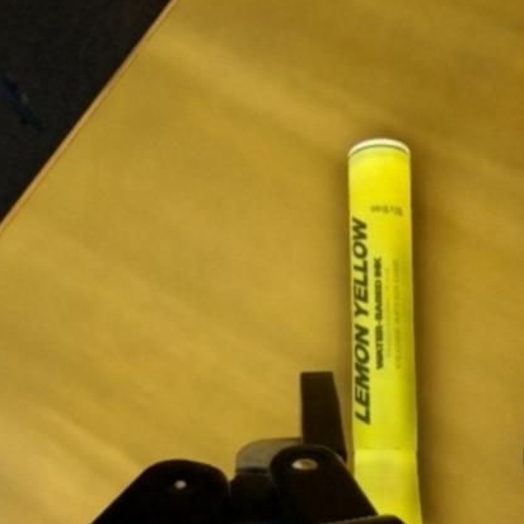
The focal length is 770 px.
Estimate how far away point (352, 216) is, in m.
0.224
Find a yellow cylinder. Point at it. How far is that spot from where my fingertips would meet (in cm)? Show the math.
Where the fingertips would meet: pixel (425, 413), depth ≈ 16.8 cm
Yellow cylinder: pixel (386, 344), depth ≈ 20.4 cm
Forward = object depth - fingertip depth = 20.4 - 16.8 = 3.6 cm
Right of the fingertips ≈ -0.2 cm
Down from the fingertips ≈ -1.2 cm
Total distance = √(forward² + right² + down²) = √(3.6² + (-0.2)² + (-1.2)²) = 3.8 cm
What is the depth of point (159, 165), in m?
0.247
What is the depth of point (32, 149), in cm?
110.6
